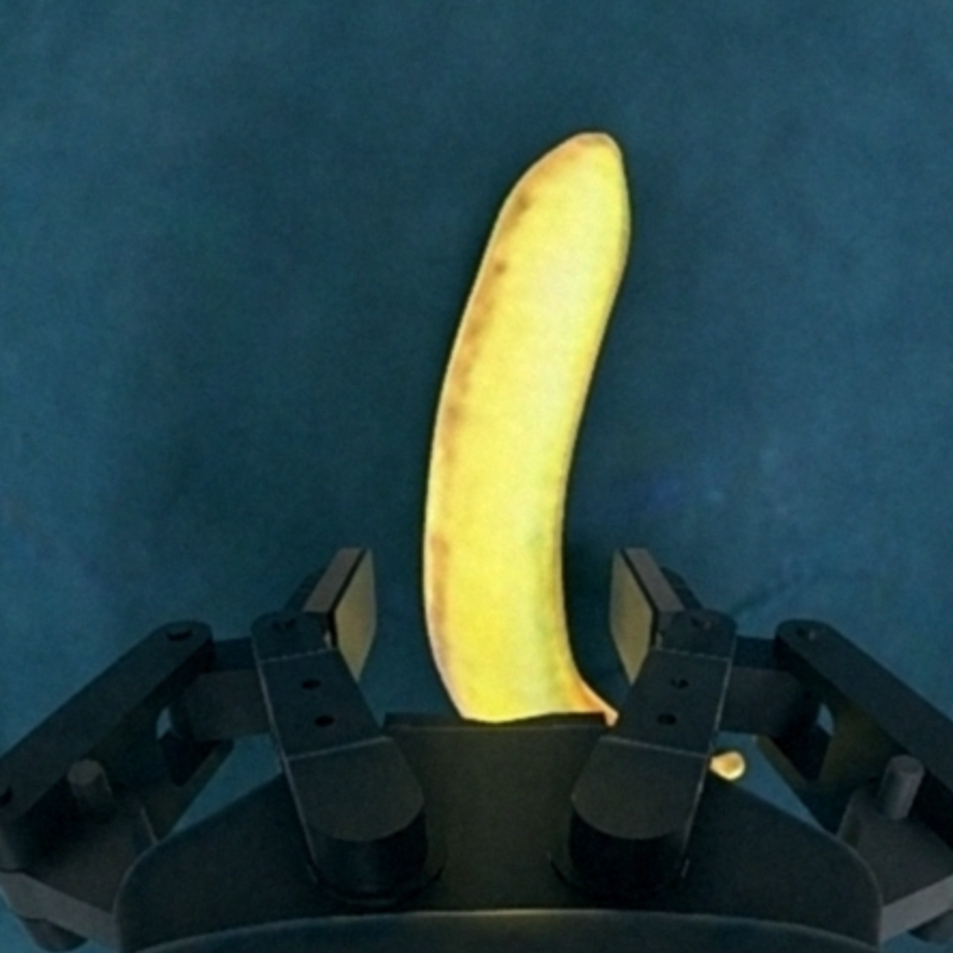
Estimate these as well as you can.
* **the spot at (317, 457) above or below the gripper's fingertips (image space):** Above
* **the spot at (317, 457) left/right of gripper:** Left
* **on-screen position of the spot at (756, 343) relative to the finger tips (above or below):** Above
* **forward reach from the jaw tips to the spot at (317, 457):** 1 in
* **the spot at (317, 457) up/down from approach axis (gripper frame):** Up by 1 in
